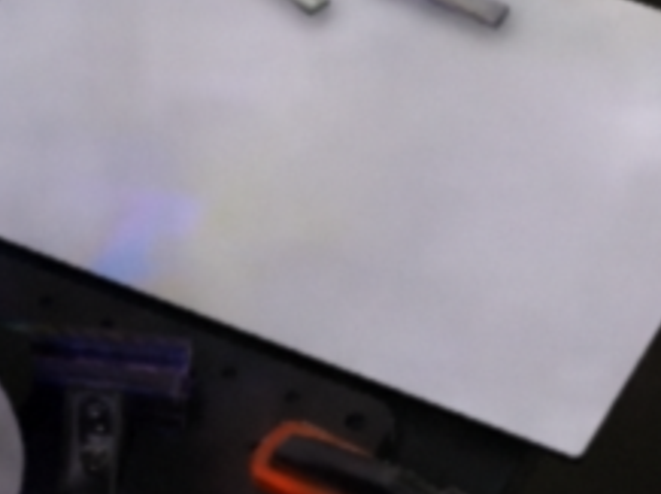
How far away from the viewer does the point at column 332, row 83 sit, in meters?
Around 1.90 m
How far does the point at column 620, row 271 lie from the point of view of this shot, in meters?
Around 1.84 m
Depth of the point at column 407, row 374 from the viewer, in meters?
Around 1.81 m
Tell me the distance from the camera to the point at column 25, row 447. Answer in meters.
Around 1.79 m
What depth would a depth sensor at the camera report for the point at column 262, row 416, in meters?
Around 1.80 m
